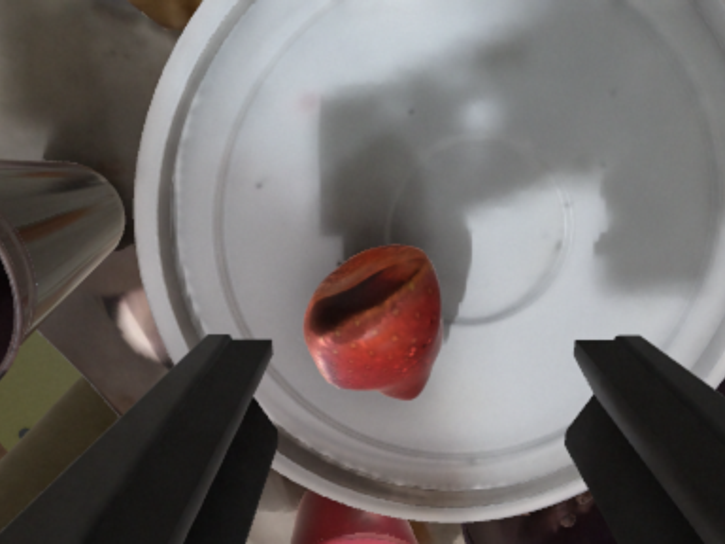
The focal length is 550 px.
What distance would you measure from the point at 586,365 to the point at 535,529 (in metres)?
0.33

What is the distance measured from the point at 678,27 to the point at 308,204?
4.39 inches

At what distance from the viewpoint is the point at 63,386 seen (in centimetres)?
108.6

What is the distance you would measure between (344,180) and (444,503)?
0.344ft

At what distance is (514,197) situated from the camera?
15.7cm

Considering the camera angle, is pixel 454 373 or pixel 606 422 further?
pixel 454 373

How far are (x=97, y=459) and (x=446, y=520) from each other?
0.13 meters

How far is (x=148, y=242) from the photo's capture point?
139mm

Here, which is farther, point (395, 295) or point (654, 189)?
point (654, 189)

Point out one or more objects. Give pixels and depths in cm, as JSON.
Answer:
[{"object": "red strawberry", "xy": [384, 329], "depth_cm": 12.7}]

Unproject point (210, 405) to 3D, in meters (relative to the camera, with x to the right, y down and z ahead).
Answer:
(-0.021, 0.019, 0.077)

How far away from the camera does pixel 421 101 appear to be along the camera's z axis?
0.14 m

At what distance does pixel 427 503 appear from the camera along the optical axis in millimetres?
171

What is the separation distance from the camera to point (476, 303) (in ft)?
0.54

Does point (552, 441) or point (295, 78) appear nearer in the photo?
point (295, 78)

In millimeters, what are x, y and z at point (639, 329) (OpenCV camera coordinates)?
(88, 18, 170)

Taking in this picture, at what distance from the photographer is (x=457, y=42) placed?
0.467 feet

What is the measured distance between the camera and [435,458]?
174 mm
